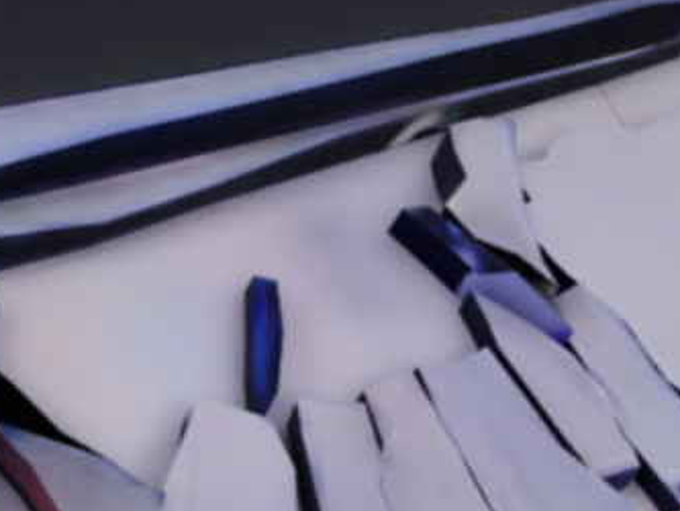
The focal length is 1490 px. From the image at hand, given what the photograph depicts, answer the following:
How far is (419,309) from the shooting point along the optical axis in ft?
3.48

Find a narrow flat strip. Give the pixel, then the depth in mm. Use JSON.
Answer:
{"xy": [442, 491], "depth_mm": 927}

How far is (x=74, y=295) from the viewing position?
967mm

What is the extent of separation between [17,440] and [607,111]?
648mm

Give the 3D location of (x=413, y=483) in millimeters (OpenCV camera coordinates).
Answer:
(46, 142, 922)

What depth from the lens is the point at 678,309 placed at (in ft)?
3.63

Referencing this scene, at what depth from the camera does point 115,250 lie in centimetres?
100.5

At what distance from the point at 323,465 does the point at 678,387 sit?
288 mm

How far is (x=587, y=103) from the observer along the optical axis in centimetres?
128.4

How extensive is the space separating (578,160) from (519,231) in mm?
116

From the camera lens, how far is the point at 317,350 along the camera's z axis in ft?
3.29

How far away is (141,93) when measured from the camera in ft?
3.32

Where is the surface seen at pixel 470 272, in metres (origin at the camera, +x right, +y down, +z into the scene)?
(0.092, 0.013, 1.062)

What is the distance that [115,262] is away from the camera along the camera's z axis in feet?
3.27
